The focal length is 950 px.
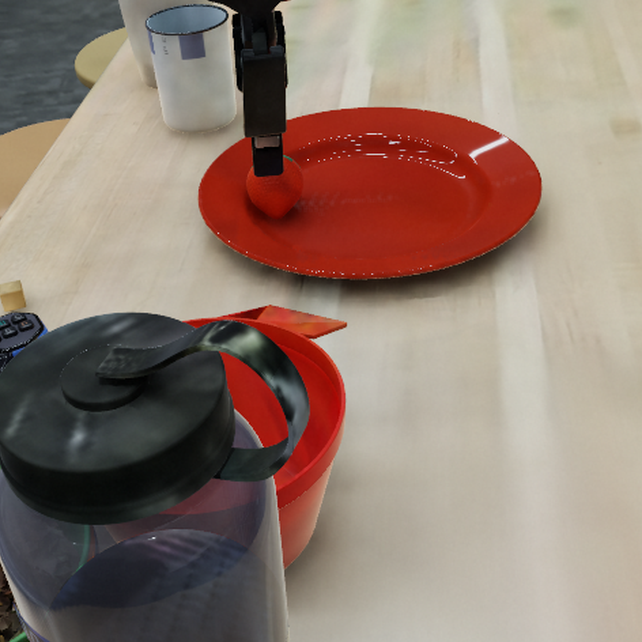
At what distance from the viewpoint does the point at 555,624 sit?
441 millimetres

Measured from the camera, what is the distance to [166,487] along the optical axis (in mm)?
255

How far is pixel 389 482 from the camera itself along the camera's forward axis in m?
0.515

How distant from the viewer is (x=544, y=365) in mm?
588

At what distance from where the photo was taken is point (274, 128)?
635 millimetres

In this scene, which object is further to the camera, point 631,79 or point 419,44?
point 419,44

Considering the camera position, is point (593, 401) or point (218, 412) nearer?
point (218, 412)

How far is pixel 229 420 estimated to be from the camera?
0.902ft

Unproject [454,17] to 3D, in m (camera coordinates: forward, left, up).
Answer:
(1.067, -0.147, 0.335)

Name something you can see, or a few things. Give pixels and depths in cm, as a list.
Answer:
- red plate [362, 211]: 73.4 cm
- small white cup [185, 55]: 82.0 cm

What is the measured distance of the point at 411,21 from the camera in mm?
1065

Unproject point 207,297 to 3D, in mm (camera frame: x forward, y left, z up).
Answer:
(661, 79, 17)

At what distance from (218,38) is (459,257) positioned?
0.330 m

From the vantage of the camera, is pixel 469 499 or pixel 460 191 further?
pixel 460 191

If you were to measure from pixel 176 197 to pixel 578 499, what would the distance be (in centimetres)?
42.0

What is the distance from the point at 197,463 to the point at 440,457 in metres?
0.289

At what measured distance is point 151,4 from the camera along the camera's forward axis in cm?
89.2

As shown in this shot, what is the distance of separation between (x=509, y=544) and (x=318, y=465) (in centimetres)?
12.0
